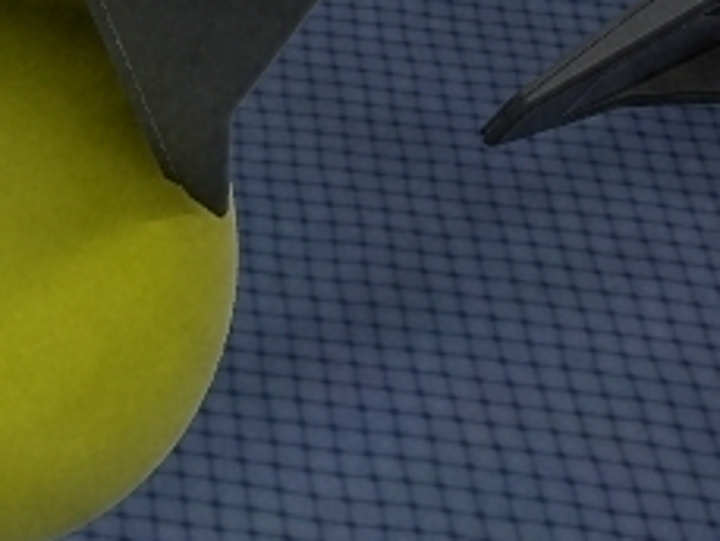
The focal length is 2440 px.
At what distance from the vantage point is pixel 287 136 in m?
0.461

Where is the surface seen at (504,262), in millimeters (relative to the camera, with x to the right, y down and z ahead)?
(25, -1, 437)

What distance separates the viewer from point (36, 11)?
0.186m

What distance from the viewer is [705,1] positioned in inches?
13.86

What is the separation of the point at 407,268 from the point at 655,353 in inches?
1.81

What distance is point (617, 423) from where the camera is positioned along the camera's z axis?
1.337ft

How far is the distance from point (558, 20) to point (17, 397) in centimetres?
31.6

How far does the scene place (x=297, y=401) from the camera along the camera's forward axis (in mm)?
407

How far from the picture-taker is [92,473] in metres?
0.205

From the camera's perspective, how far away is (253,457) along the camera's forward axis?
0.397m

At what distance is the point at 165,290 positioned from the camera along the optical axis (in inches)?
7.79

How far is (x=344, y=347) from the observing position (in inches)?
16.45

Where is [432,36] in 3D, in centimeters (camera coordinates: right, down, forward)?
(1.4, -4.7, 48.8)

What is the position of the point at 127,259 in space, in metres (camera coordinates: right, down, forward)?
(-0.018, -0.001, 0.192)
